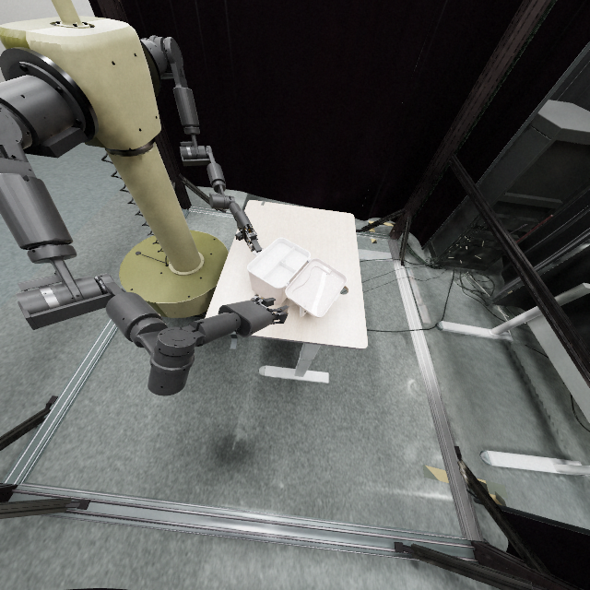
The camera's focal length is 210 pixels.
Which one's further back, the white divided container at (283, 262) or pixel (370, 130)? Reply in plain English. Ranking the white divided container at (283, 262) and pixel (370, 130) by depth, the farther comes out as pixel (370, 130).
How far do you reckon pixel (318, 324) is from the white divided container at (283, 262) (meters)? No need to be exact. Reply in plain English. The straight-line distance between pixel (318, 324) and the white divided container at (283, 262) is 0.3 m.
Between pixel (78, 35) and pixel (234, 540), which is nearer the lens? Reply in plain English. For pixel (234, 540) versus pixel (78, 35), closer to the camera is pixel (78, 35).
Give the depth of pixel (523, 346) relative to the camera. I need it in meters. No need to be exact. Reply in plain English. From where the picture was taken, pixel (523, 346) is about 1.5 m away.
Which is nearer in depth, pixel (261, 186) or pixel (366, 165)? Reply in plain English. The nearer to the camera, of pixel (261, 186) and pixel (366, 165), is pixel (366, 165).
